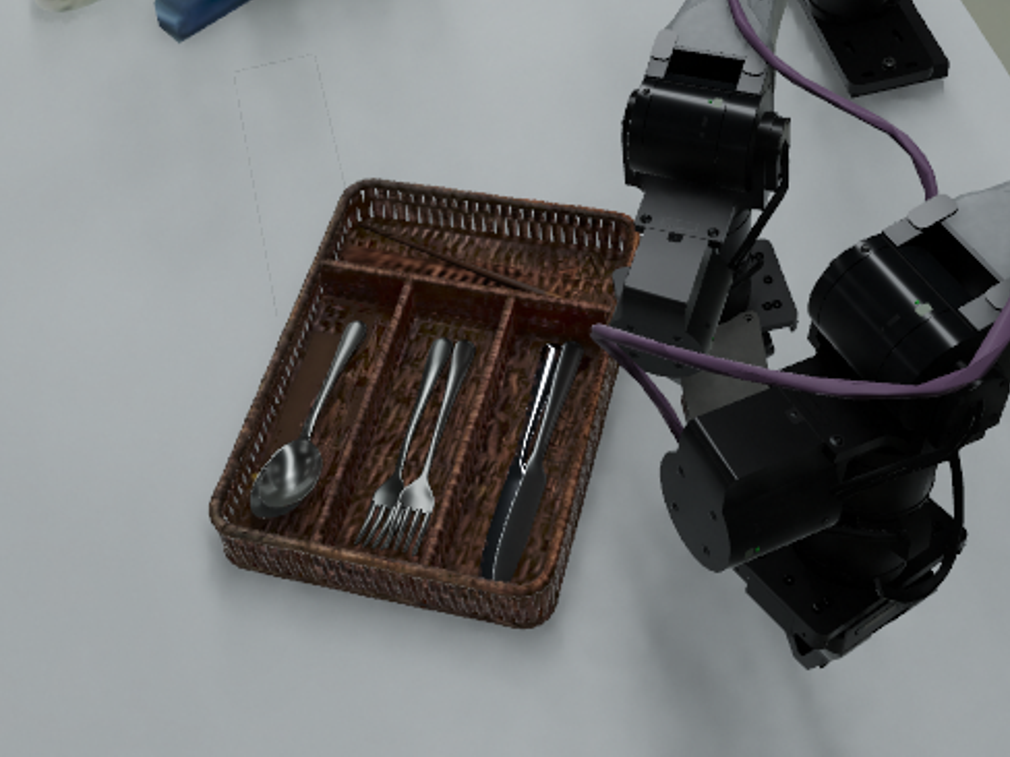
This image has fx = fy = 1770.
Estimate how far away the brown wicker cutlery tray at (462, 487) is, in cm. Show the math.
Physical span ≈ 24.4 cm
Edges: (273, 355), (602, 429)
Apparent span = √((602 − 273)² + (429 − 355)²) = 337 px
Distance from the camera = focal length × physical span / apparent span = 1770 × 24.4 / 337 = 128.2 cm
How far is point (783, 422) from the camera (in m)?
0.768
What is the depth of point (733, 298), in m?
1.063
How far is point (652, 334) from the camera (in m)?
0.977
